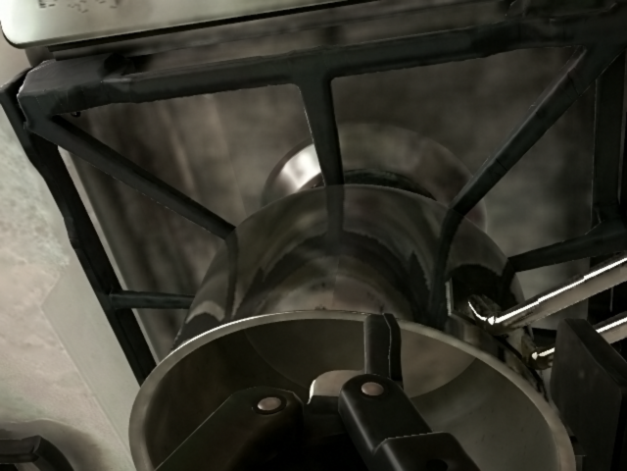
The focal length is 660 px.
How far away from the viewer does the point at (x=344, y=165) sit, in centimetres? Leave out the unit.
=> 37.0
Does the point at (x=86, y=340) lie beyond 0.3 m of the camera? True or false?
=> true
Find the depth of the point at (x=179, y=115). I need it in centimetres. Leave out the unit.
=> 37.5
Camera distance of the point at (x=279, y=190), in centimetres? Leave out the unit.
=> 39.2
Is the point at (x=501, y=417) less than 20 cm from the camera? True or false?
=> false
